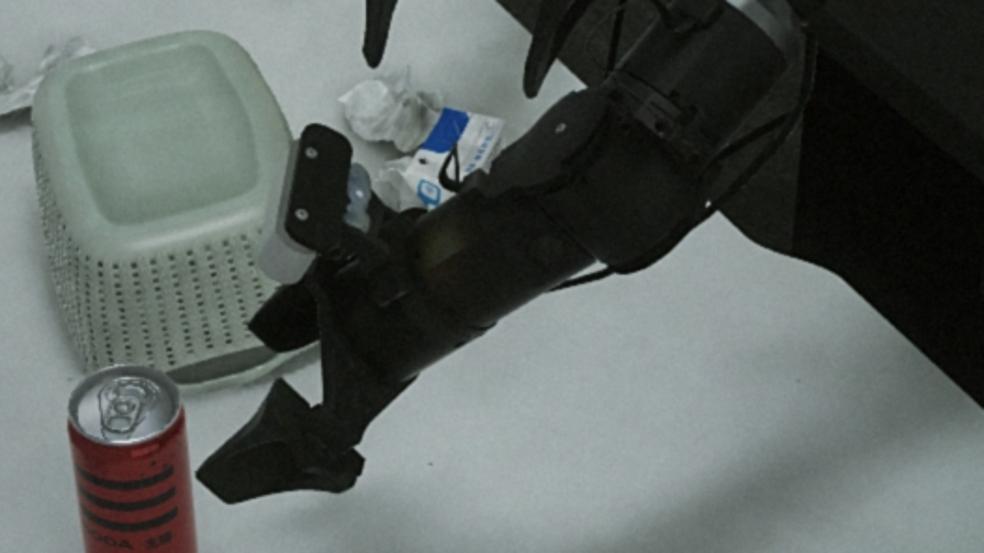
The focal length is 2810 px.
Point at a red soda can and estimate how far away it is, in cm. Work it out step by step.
Location: (126, 501)
Edges: (74, 485), (192, 474)
Size in the image = √((192 − 74)² + (485 − 474)²) = 119 px
Real size ≈ 5.6 cm
Depth = focal length × real size ÷ size in the image = 2810 × 5.6 ÷ 119 = 132.2 cm
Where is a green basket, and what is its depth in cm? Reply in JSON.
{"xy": [204, 167], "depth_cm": 153.1}
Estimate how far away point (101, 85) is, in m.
1.597
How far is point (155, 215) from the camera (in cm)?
150.6
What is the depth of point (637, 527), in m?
1.449
